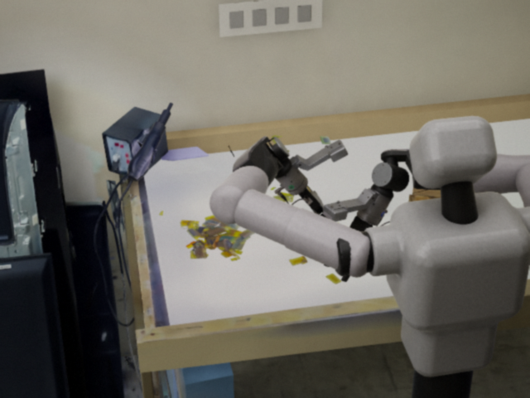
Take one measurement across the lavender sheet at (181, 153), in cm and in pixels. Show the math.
Actual size ~ 11.6 cm
Endpoints: (163, 156), (203, 151)
Apparent size = sqrt((203 - 163)**2 + (156 - 151)**2) = 40 px
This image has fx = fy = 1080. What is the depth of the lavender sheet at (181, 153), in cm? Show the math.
Distance from the camera = focal length * actual size / apparent size = 1080 * 11.6 / 40 = 313.2 cm
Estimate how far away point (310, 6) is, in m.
3.037
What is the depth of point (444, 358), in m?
2.285
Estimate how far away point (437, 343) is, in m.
2.255
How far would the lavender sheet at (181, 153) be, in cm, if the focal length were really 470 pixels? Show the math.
Distance from the camera = focal length * actual size / apparent size = 470 * 11.6 / 40 = 136.3 cm
